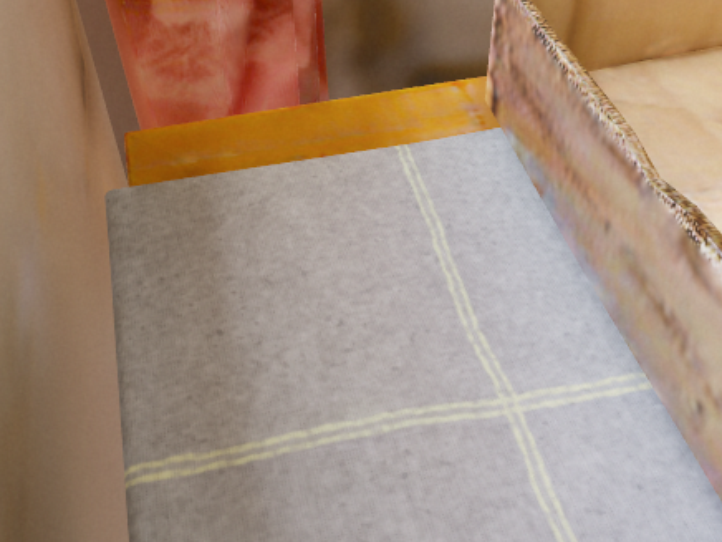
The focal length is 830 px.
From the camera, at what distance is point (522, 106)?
14.80 inches

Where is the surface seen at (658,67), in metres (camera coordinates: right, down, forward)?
(0.151, -0.103, 0.424)

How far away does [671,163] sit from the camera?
1.217 ft

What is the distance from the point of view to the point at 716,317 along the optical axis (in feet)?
0.85

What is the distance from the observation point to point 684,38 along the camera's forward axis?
426mm

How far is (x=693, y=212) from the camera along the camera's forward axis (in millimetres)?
262

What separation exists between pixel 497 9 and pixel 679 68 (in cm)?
10.8

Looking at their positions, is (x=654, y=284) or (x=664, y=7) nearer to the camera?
(x=654, y=284)

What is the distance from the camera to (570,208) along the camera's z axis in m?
0.35

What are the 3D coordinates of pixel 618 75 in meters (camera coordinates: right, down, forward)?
(0.130, -0.098, 0.420)

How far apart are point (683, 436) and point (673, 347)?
33 mm

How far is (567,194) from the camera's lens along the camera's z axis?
346 millimetres

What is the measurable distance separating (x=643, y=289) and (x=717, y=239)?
0.05m

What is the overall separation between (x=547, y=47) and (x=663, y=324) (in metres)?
0.12

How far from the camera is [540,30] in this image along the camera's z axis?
341 mm

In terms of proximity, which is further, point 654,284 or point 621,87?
point 621,87

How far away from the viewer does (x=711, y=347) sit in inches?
10.42

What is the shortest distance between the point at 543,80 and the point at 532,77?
0.47 inches

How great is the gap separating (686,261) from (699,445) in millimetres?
64

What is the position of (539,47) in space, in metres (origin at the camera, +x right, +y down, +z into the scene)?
(0.074, -0.093, 0.346)
